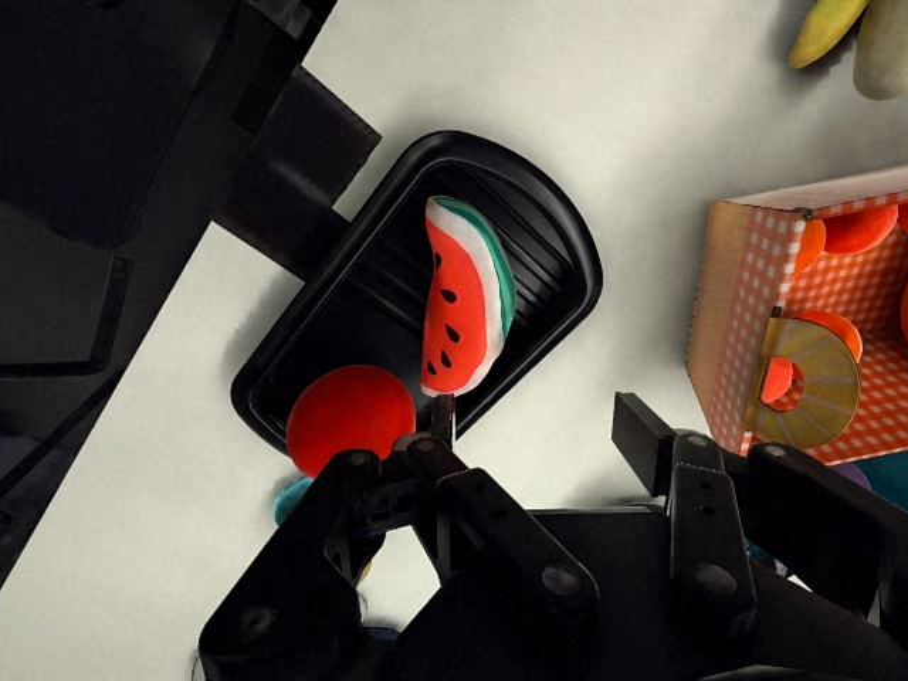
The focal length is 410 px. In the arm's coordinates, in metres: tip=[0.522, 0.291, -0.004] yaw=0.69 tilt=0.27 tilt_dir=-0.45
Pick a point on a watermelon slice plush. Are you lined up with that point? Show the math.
Watermelon slice plush: pixel (458, 294)
Spot straight below the gripper: (496, 327)
Error right in the picture ≈ -0.020 m
Error up in the picture ≈ 0.017 m
Picture right, in the arm's axes = (cos(yaw), sin(yaw)) = (cos(0.69), sin(0.69)) = (0.771, 0.637)
Picture up, in the arm's axes = (-sin(yaw), cos(yaw)) = (-0.637, 0.771)
Move = error right * picture right + error up * picture up = -0.020 * (0.771, 0.637) + 0.017 * (-0.637, 0.771) = (-0.026, 0.000) m
Target = tip + move = (0.522, 0.291) + (-0.026, 0.000) = (0.496, 0.291) m
Length of the move = sqrt((-0.026)^2 + 0.000^2) = 0.026 m
Lined up (within 0.02 m)? 0.026 >= 0.02, so no
